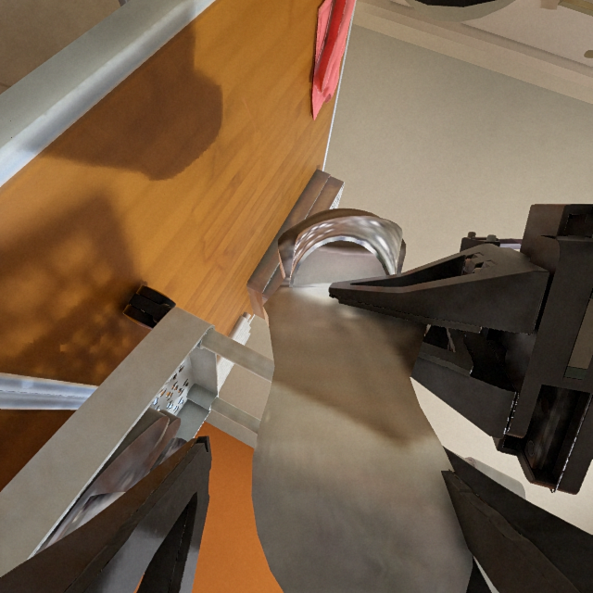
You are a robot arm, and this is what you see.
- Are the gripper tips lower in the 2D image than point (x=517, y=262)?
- Yes
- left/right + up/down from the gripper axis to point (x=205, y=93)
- Left: 0.071 m and up: 0.147 m
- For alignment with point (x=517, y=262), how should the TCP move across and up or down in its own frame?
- Right: 0.074 m and up: 0.051 m
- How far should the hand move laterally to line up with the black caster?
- Left: 0.125 m
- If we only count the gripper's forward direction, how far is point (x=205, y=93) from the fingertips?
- 0.192 m
